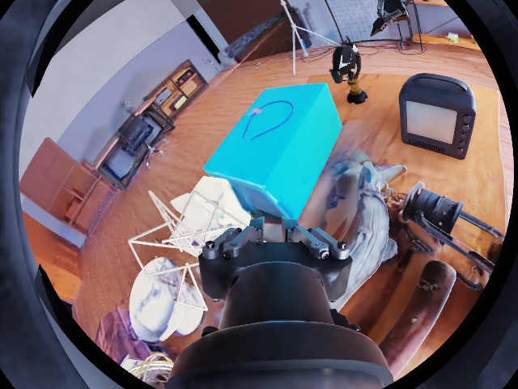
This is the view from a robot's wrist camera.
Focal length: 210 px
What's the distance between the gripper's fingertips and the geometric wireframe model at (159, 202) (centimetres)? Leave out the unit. 19.5
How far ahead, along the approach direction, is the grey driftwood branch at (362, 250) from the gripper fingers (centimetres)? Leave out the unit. 6.2
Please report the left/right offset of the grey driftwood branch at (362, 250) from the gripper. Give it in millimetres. right 144
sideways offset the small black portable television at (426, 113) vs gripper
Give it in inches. right 13.4
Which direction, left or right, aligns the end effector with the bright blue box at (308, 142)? right
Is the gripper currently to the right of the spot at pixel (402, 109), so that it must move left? nope
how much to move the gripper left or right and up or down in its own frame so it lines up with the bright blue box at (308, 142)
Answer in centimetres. right 8.6 and up 9.7
